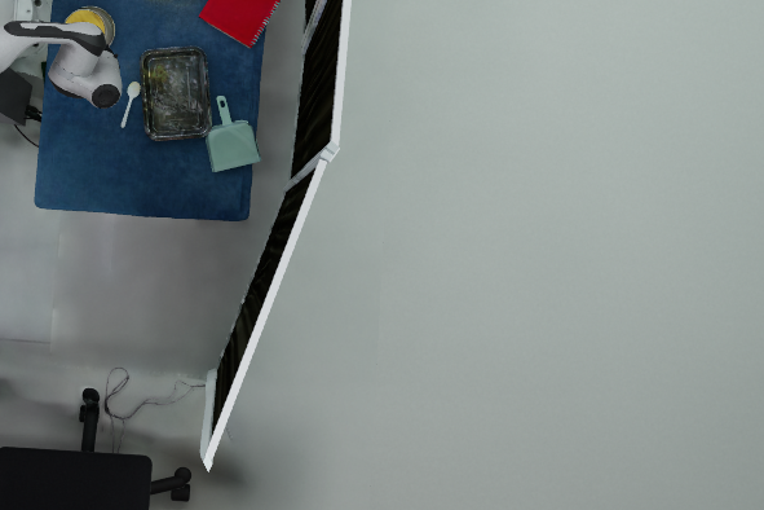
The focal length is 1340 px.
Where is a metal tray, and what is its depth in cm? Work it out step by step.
Pixel: (182, 111)
Edge pixels: (172, 48), (179, 139)
Size in pixels = sqrt((179 - 172)**2 + (139 - 48)**2) = 91 px
True size ~ 26.0 cm
Depth = focal length * true size / size in pixels = 1340 * 26.0 / 91 = 382.9 cm
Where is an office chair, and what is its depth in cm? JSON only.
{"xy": [102, 506], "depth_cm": 388.5}
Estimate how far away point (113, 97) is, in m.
3.25
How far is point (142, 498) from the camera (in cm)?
389.3
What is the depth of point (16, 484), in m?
3.88
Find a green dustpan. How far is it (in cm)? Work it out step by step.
Pixel: (237, 149)
Edge pixels: (220, 96), (237, 166)
Size in pixels = sqrt((237 - 220)**2 + (166 - 96)**2) = 72 px
True size ~ 20.5 cm
Depth = focal length * true size / size in pixels = 1340 * 20.5 / 72 = 381.5 cm
